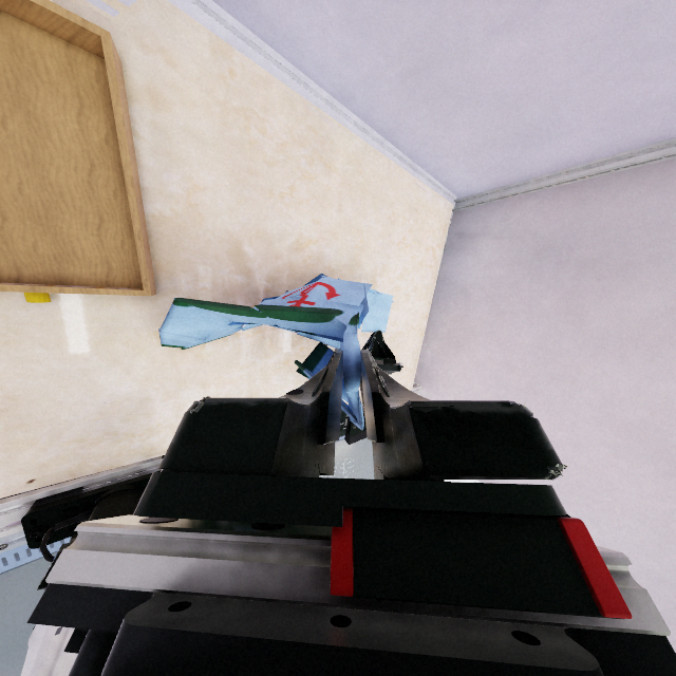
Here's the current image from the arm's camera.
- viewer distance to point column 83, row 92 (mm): 242
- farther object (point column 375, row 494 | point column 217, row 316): point column 217, row 316
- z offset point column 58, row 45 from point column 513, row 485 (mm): 200
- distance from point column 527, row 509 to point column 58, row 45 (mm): 535
